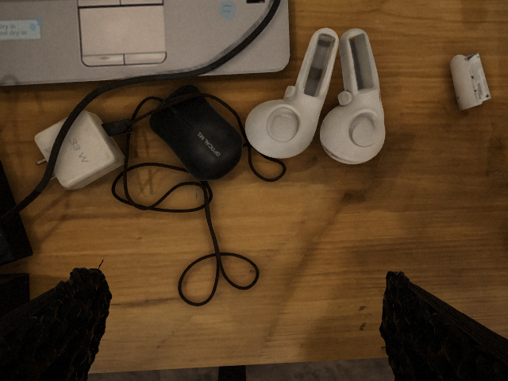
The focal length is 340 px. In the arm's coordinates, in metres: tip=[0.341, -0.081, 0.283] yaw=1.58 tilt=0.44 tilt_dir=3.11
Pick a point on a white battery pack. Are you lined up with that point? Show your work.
White battery pack: at (470, 84)
Where the gripper would land: (239, 202)
Offset right in the image ≈ 0.232 m
Offset up in the image ≈ 0.131 m
Image right, in the arm's axes = (cos(yaw), sin(yaw)) = (cos(1.58), sin(1.58)) = (-0.009, 1.000)
Image up, in the arm's axes = (-sin(yaw), cos(yaw)) = (-1.000, -0.009)
Move = offset right · image right + offset up · image up = 0.232 · (-0.009, 1.000) + 0.131 · (-1.000, -0.009) = (-0.133, 0.231) m
New position = tip + move = (0.341, -0.081) + (-0.133, 0.231) = (0.208, 0.150) m
Length of the move = √((-0.133)² + 0.231²) = 0.267 m
Lined up (within 0.02 m)? 0.267 ≥ 0.02, so no
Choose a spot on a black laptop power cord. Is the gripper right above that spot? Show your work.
Black laptop power cord: at (219, 61)
Where the gripper would land: (239, 202)
Offset right in the image ≈ -0.025 m
Offset up in the image ≈ 0.142 m
Image right, in the arm's axes = (cos(yaw), sin(yaw)) = (cos(1.58), sin(1.58)) = (-0.009, 1.000)
Image up, in the arm's axes = (-sin(yaw), cos(yaw)) = (-1.000, -0.009)
Move = offset right · image right + offset up · image up = -0.025 · (-0.009, 1.000) + 0.142 · (-1.000, -0.009) = (-0.142, -0.026) m
New position = tip + move = (0.341, -0.081) + (-0.142, -0.026) = (0.199, -0.107) m
Length of the move = √((-0.142)² + (-0.026)²) = 0.144 m
Lined up (within 0.02 m)? 0.144 ≥ 0.02, so no
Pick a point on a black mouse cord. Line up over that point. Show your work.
Black mouse cord: at (203, 187)
Where the gripper would land: (239, 202)
Offset right in the image ≈ -0.038 m
Offset up in the image ≈ 0.015 m
Image right, in the arm's axes = (cos(yaw), sin(yaw)) = (cos(1.58), sin(1.58)) = (-0.009, 1.000)
Image up, in the arm's axes = (-sin(yaw), cos(yaw)) = (-1.000, -0.009)
Move = offset right · image right + offset up · image up = -0.038 · (-0.009, 1.000) + 0.015 · (-1.000, -0.009) = (-0.015, -0.038) m
New position = tip + move = (0.341, -0.081) + (-0.015, -0.038) = (0.326, -0.119) m
Length of the move = √((-0.015)² + (-0.038)²) = 0.041 m
Lined up already (within 0.02 m)? 0.041 ≥ 0.02, so no
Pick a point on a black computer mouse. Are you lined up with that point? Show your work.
Black computer mouse: at (177, 126)
Where the gripper would land: (239, 202)
Offset right in the image ≈ -0.063 m
Offset up in the image ≈ 0.076 m
Image right, in the arm's axes = (cos(yaw), sin(yaw)) = (cos(1.58), sin(1.58)) = (-0.009, 1.000)
Image up, in the arm's axes = (-sin(yaw), cos(yaw)) = (-1.000, -0.009)
Move = offset right · image right + offset up · image up = -0.063 · (-0.009, 1.000) + 0.076 · (-1.000, -0.009) = (-0.075, -0.064) m
New position = tip + move = (0.341, -0.081) + (-0.075, -0.064) = (0.266, -0.145) m
Length of the move = √((-0.075)² + (-0.064)²) = 0.099 m
Lined up (within 0.02 m)? 0.099 ≥ 0.02, so no
